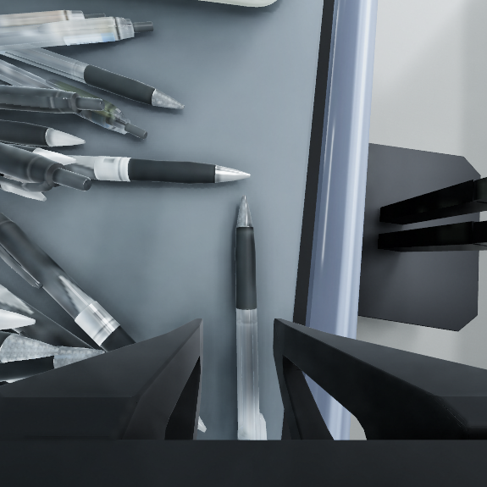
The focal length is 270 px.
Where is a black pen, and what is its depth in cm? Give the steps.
Pixel: (76, 102)
Edge pixels: (9, 109), (11, 85)
Apparent span = sqrt((11 - 9)^2 + (109 - 85)^2) = 24 px
Real span: about 1.1 cm
Depth = focal length * real span / apparent span = 270 * 1.1 / 24 = 12.4 cm
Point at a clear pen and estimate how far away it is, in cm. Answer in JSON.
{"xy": [246, 427], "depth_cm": 10.8}
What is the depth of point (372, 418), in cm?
4.1
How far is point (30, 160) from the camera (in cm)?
8.8
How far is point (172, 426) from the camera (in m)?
0.074
